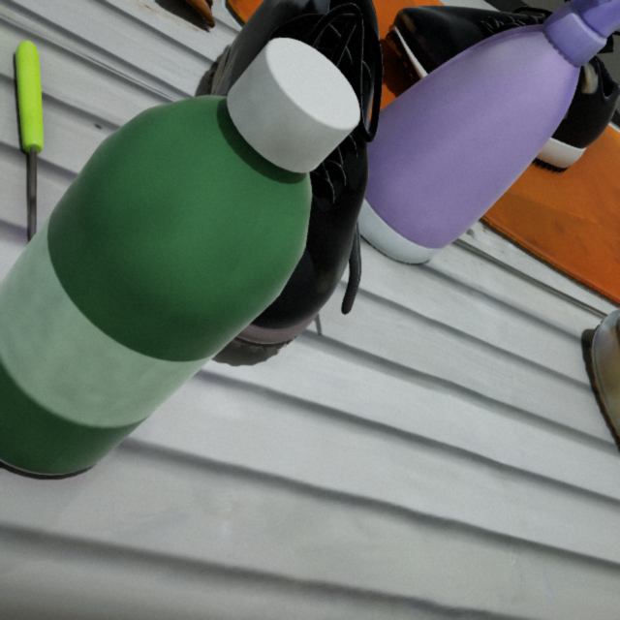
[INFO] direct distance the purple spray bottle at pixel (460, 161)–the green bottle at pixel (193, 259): 269 millimetres
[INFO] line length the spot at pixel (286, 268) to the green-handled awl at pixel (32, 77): 208 millimetres
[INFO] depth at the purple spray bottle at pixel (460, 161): 454 millimetres
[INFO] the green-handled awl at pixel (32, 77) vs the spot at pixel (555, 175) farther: the spot at pixel (555, 175)
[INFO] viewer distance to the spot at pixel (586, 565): 458 millimetres
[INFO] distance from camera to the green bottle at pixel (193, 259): 216 millimetres
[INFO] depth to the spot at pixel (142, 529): 304 millimetres
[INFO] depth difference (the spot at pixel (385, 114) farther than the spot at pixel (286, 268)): 250 millimetres
